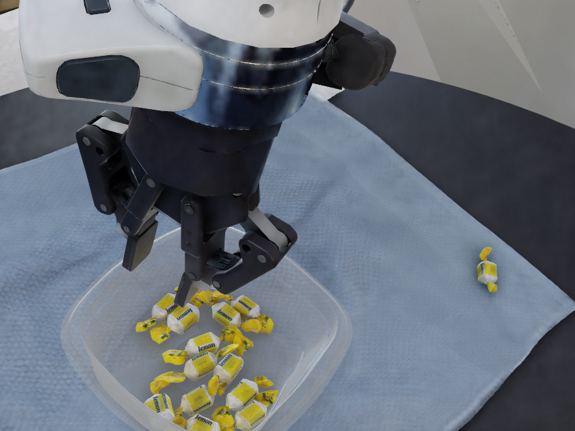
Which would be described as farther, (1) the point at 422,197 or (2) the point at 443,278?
(1) the point at 422,197

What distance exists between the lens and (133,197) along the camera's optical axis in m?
0.393

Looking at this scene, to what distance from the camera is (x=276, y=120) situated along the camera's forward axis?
1.012 ft

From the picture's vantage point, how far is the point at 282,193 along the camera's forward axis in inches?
25.32

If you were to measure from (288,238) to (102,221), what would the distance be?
0.846 ft

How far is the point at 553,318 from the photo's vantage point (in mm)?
597

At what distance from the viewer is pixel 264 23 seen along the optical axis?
0.857ft

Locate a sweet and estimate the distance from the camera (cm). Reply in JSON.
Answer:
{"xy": [174, 320], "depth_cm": 51.7}

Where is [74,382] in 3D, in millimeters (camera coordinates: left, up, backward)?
(148, -116, -485)

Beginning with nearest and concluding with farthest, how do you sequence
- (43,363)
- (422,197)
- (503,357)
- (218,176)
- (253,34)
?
1. (253,34)
2. (218,176)
3. (43,363)
4. (503,357)
5. (422,197)

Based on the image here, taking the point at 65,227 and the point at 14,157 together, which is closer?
the point at 65,227

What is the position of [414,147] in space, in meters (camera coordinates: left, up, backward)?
(-0.133, 0.071, -0.736)

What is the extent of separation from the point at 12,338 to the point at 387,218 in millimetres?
335

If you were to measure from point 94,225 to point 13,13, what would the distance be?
5.834 ft

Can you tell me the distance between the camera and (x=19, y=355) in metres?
0.492

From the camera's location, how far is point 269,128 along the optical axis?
32.6 centimetres

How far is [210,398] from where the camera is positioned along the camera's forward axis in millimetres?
478

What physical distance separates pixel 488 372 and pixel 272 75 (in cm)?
36.0
